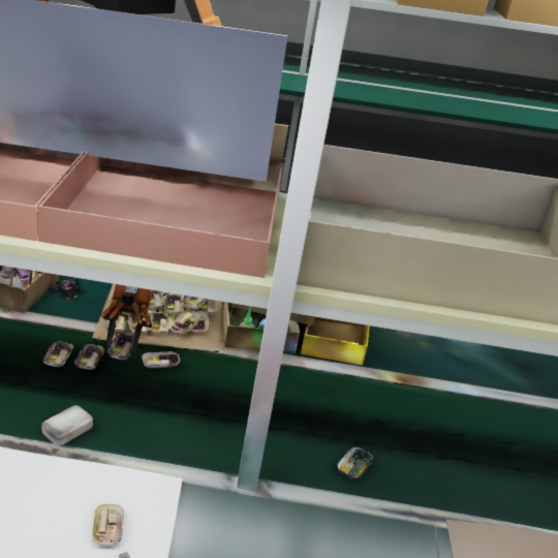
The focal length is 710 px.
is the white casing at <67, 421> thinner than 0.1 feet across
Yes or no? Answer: No
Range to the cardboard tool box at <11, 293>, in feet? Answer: 6 feet
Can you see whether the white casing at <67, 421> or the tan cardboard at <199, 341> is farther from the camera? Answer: The tan cardboard
